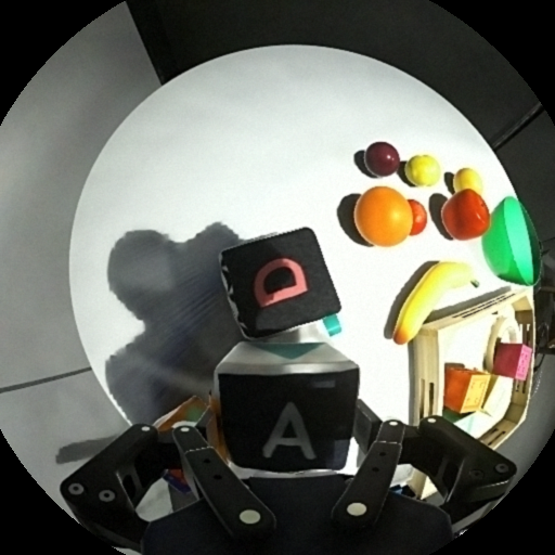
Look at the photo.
Relative to the camera, the green bowl @ (502, 241) sits at a depth of 18.7 centimetres.
By my estimate, the large red apple @ (463, 211) is 20.2 centimetres from the camera.
From the camera's viewpoint, the farther of the spot at (51, 222) and the orange fruit @ (376, 209) is the spot at (51, 222).
Straight-line distance, the orange fruit @ (376, 209) to the spot at (221, 69): 45.8 centimetres.
Measured in 3D, the distance from the yellow banana @ (411, 313) to the large red apple @ (463, 211) is 15.7 centimetres.
In the real scene, the dark purple plum @ (375, 157) and the spot at (370, 232) are separated by 11.3 centimetres, point to point.
